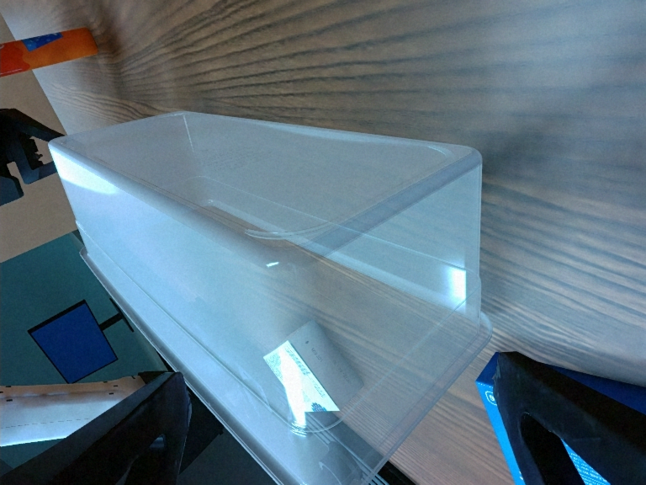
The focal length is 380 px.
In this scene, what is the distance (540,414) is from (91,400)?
524 mm

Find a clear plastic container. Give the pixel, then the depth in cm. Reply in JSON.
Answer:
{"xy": [315, 277], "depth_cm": 10.5}

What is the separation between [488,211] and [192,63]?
252 mm

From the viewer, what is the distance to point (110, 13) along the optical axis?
36.2 centimetres

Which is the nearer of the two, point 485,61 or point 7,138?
point 485,61

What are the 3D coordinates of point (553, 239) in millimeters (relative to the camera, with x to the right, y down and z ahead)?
(98, -1, 162)

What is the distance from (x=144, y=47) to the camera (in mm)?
348

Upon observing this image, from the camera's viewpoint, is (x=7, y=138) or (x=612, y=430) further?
(x=7, y=138)

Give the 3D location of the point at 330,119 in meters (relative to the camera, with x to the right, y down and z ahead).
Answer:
(0.004, -0.071, 0.222)

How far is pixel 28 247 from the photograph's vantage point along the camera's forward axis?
0.85 metres

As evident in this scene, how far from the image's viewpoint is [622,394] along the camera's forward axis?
16.6cm

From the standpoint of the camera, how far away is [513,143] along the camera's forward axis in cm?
15.4

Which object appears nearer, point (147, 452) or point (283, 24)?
point (147, 452)

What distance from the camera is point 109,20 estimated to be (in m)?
0.37

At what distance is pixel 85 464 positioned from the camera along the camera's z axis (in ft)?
0.20

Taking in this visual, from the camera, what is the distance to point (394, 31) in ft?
0.55

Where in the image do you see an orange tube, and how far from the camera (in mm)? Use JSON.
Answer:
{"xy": [33, 58], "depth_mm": 395}

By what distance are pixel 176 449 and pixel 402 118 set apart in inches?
6.39

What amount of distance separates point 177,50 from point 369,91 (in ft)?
0.65
